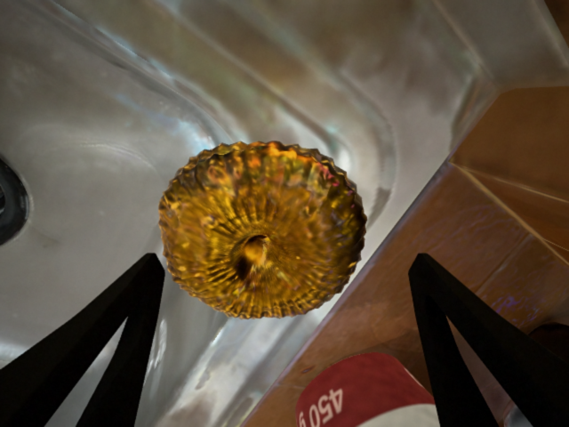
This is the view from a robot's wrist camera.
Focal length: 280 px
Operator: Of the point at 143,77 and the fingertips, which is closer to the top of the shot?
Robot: The point at 143,77
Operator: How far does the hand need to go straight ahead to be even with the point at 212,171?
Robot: 1.3 centimeters
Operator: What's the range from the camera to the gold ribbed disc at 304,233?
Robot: 10.7 centimeters
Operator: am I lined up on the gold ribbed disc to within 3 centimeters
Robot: Yep
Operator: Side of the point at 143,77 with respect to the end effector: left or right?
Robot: Left
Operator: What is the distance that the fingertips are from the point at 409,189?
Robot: 8.3 centimeters
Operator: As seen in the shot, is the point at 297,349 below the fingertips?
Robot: Yep
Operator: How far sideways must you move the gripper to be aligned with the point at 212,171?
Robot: 2.5 centimeters to the left
